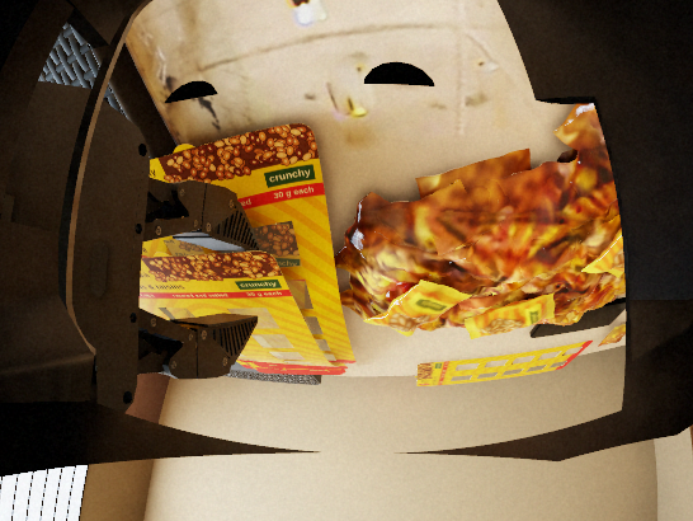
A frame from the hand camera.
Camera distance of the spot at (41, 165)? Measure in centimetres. 3.8 centimetres
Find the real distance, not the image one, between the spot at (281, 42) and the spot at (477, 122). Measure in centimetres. 12.2 centimetres
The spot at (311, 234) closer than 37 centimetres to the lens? yes
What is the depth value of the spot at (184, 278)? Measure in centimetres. 20.9 centimetres
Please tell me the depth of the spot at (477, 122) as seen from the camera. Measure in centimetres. 16.6 centimetres
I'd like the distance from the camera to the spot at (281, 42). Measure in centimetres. 13.5 centimetres
